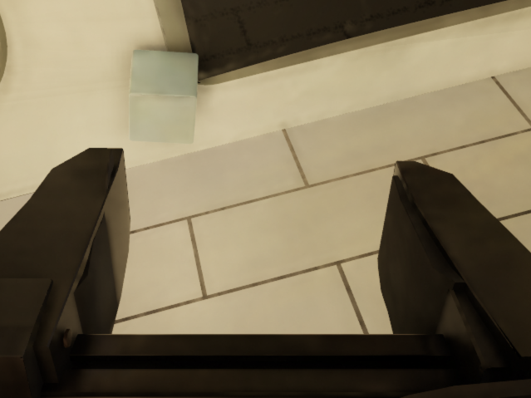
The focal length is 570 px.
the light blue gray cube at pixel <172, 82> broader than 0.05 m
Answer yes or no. No.
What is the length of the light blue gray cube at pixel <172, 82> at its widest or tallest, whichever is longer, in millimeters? 33 mm.
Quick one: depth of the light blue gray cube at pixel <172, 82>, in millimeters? 195 mm.
